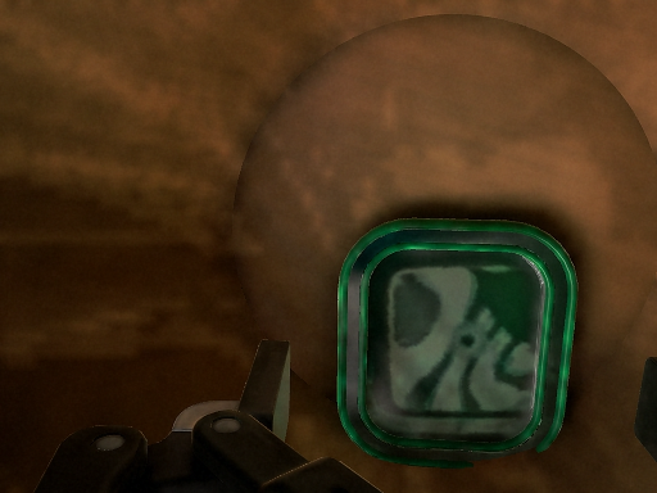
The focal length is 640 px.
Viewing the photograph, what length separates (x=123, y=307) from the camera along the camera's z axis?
19.5 cm

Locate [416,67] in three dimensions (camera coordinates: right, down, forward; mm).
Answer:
(28, -56, 201)

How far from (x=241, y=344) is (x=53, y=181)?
8.8 centimetres

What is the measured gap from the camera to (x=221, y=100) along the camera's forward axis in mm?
196

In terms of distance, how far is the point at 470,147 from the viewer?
206 mm

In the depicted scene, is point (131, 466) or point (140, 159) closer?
point (131, 466)

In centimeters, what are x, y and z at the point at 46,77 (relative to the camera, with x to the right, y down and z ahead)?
(-6.8, -4.1, 15.3)

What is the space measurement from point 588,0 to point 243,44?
99 millimetres

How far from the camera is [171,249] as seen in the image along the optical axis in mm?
206

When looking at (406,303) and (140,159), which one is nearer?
(140,159)

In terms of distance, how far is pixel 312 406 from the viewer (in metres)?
0.231

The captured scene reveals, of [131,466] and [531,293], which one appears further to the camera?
[531,293]

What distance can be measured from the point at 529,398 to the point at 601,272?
0.050 m

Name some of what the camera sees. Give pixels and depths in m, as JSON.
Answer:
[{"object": "small green square", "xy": [466, 302], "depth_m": 0.214}]

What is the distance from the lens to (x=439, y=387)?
223 millimetres

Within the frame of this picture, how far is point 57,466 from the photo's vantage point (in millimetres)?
97

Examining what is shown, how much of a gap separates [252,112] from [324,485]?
143 millimetres

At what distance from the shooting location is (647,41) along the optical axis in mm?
180
